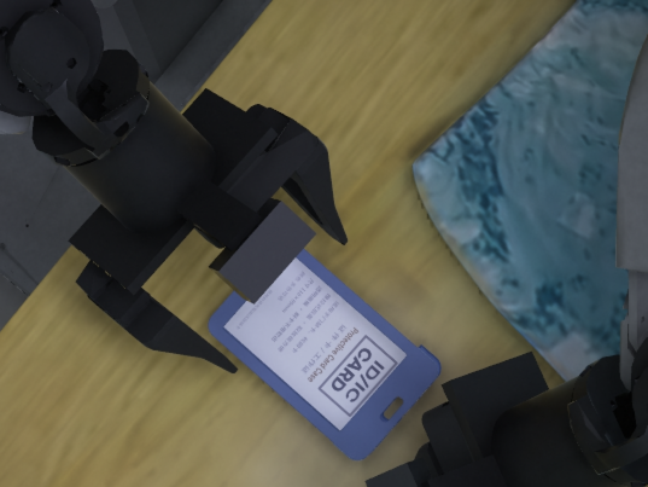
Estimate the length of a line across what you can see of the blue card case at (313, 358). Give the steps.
Physical span ≈ 6.6 cm
Edges: (280, 396), (364, 301)
Apparent span = √((364 - 280)² + (396 - 301)²) = 127 px
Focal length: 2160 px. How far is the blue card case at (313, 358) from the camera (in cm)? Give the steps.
Distance from the camera = focal length × physical span / apparent span = 2160 × 6.6 / 127 = 112.3 cm
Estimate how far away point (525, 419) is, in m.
1.012
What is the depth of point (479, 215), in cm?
113.5
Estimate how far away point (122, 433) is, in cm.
114.5
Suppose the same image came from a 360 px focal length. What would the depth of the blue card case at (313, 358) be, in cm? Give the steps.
Distance from the camera = focal length × physical span / apparent span = 360 × 6.6 / 127 = 18.7 cm
